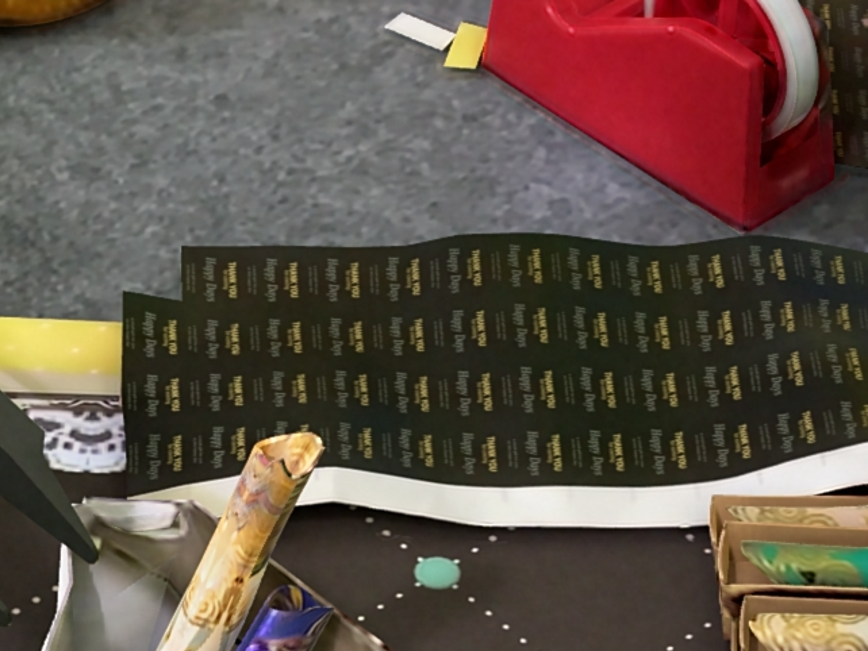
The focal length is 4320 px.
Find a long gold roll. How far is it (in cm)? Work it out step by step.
Location: (204, 624)
Edges: (200, 563), (256, 590)
Size in pixels = √((256 − 200)² + (590 − 563)²) = 62 px
Real size ≈ 1.8 cm
Distance from the camera = focal length × real size / size in pixels = 4320 × 1.8 / 62 = 125.4 cm
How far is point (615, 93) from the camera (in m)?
1.848
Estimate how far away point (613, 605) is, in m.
1.290
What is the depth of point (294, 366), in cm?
136.5
